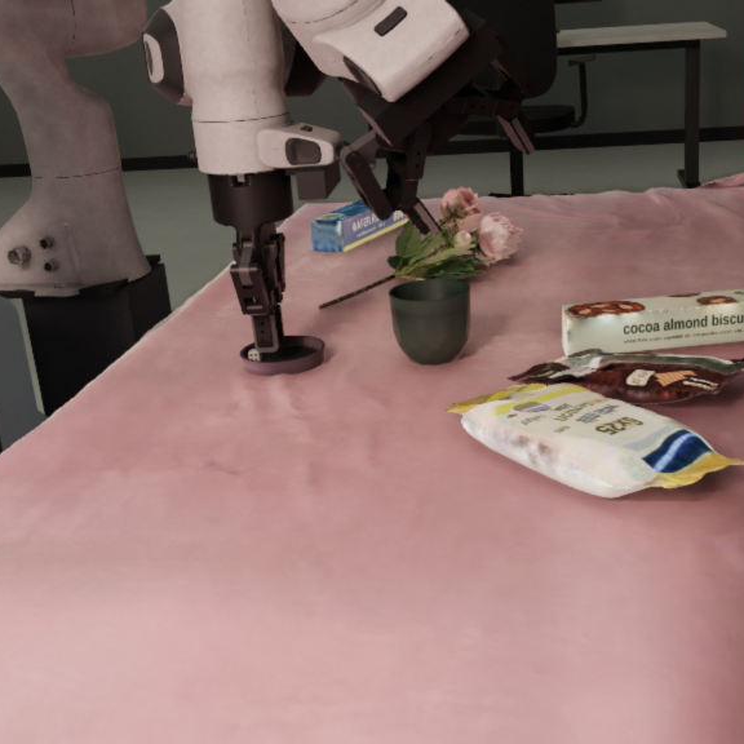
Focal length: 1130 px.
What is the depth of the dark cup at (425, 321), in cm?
105.8
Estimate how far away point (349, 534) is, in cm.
76.3
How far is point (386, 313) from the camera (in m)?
1.243
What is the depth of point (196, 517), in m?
0.803
